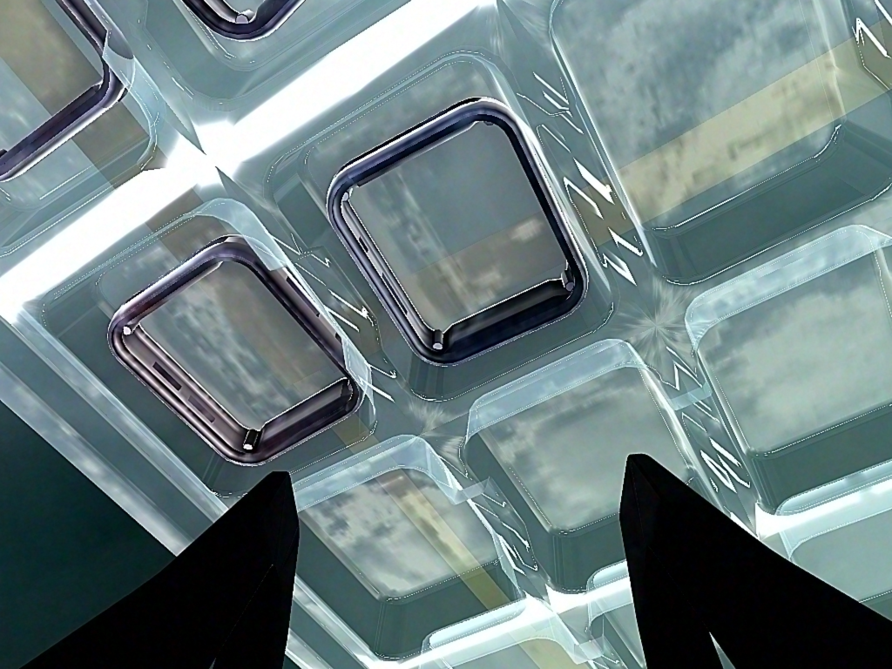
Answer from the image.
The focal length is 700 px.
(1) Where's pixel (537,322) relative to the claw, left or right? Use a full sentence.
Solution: Compared with the jaws, pixel (537,322) is off to the right.
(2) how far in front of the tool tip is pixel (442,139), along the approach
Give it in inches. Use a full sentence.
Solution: The remaining forward travel before the fingers are even with pixel (442,139) is 1.9 in.
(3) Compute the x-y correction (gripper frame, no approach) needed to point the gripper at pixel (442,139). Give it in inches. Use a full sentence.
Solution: In the gripper's own frame, pointing the fingers straight at pixel (442,139) calls for a shift of 0.1 in left and 1.7 in up.
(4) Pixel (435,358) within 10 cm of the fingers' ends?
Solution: yes
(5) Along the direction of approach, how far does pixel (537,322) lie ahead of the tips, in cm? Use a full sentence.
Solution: Looking down the gripper's axis, the fingertips are behind pixel (537,322) by 4.7 cm.
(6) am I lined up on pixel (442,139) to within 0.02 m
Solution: no
